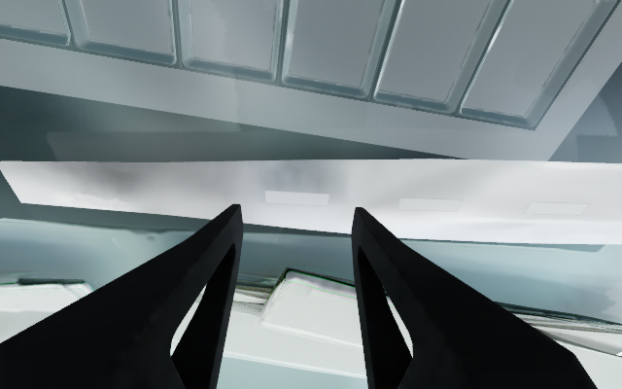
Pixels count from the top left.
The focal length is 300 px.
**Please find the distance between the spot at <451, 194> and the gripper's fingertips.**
approximately 0.064 m

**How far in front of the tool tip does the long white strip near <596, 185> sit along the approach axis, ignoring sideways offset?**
approximately 0.011 m

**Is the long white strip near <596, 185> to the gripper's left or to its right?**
right

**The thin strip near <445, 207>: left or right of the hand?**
right

